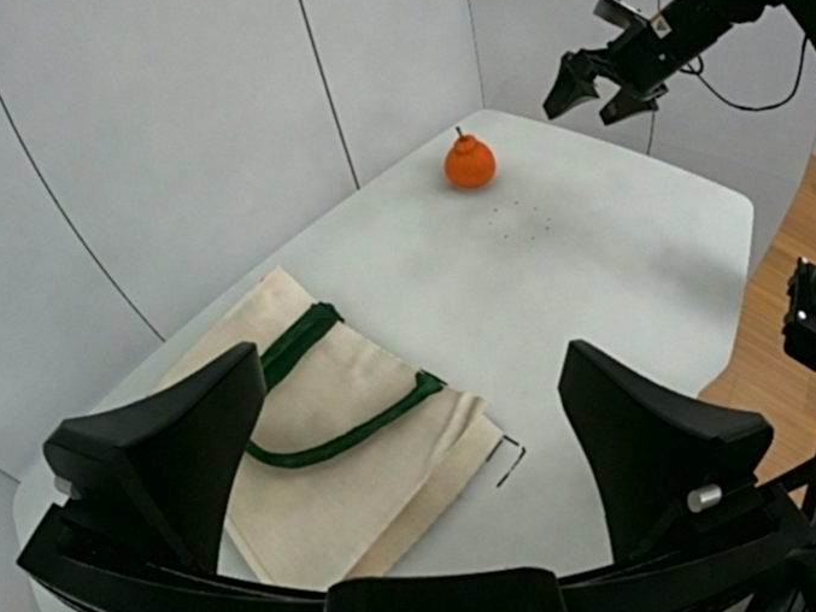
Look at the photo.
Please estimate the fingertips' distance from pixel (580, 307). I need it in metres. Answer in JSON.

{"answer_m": 0.354}

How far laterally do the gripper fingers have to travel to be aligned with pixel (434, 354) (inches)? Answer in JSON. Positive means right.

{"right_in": 1.1}

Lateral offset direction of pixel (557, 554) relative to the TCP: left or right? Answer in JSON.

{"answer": "right"}

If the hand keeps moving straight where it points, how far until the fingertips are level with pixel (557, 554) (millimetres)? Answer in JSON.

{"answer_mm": 39}

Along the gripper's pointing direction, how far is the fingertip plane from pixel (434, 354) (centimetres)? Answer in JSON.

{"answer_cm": 24.5}

